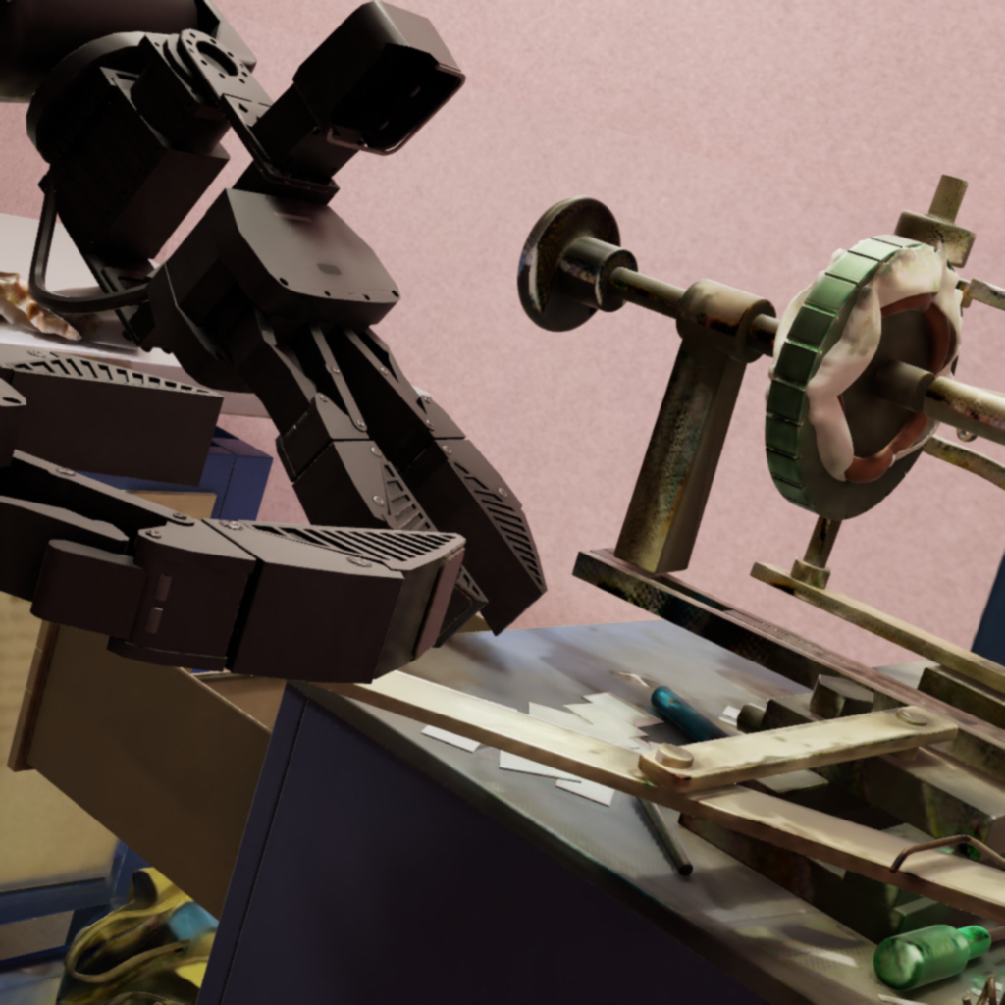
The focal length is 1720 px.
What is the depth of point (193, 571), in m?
0.335
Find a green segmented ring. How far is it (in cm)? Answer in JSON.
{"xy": [855, 327], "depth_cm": 55.7}
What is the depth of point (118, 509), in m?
0.350
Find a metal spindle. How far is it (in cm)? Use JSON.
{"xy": [559, 273], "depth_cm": 66.8}
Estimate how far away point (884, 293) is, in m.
0.564
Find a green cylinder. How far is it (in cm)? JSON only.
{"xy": [895, 964], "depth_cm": 47.9}
